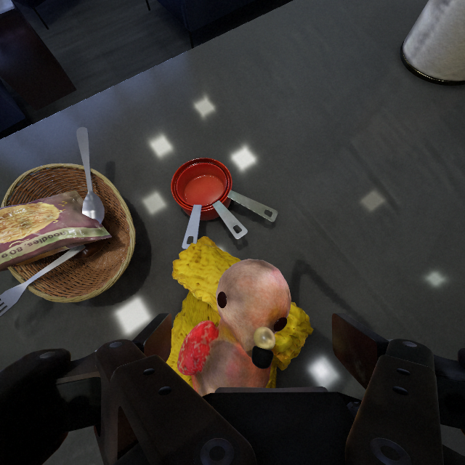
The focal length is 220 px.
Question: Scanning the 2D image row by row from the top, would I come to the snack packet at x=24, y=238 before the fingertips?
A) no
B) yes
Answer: B

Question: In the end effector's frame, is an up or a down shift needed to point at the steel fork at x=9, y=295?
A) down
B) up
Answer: A

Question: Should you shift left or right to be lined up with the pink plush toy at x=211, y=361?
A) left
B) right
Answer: A

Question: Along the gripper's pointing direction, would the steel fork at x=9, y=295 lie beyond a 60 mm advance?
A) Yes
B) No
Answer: A

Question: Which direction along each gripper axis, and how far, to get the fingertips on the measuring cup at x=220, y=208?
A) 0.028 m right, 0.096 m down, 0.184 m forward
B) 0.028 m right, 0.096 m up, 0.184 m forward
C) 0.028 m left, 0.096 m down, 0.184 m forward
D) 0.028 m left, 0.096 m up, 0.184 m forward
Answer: D

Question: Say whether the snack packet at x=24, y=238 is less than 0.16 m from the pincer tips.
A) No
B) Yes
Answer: A

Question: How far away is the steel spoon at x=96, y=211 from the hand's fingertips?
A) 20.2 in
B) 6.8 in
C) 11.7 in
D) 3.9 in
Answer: C

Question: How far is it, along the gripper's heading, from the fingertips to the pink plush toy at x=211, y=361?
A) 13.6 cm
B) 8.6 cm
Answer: B

